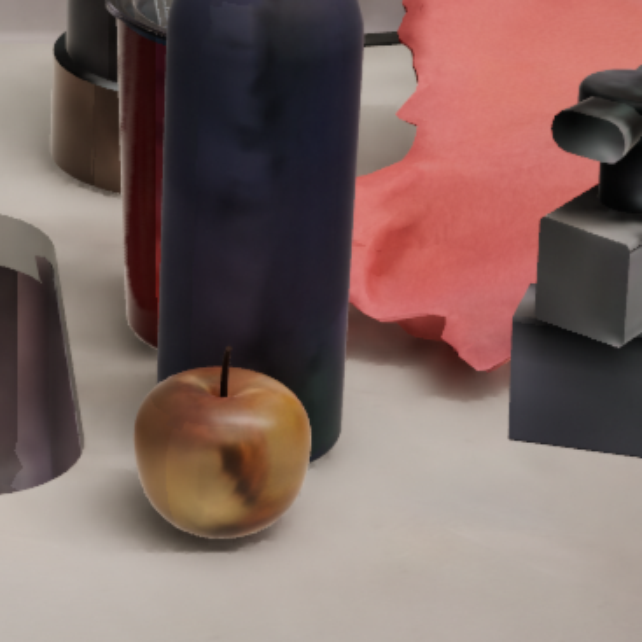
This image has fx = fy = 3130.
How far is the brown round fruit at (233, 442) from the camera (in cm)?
114.8
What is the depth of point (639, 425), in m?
0.64
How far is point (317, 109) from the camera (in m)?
1.13
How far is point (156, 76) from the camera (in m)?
1.22
